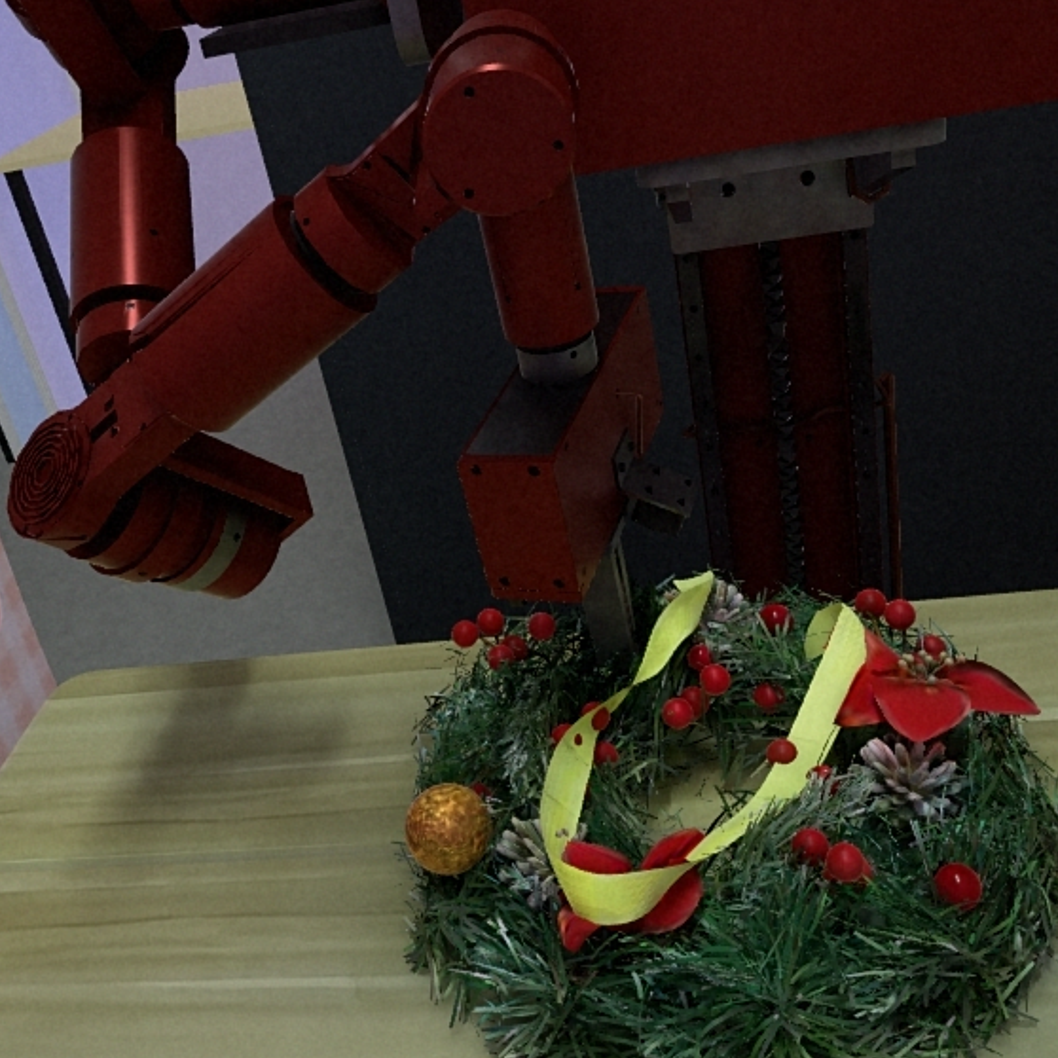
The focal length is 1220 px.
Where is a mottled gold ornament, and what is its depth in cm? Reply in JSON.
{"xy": [437, 816], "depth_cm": 52.5}
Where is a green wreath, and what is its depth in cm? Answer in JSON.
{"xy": [742, 947], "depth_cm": 47.3}
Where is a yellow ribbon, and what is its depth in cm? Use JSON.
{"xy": [628, 897], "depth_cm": 46.5}
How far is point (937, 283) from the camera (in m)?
1.519
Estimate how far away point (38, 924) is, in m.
0.619
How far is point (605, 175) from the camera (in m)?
1.506
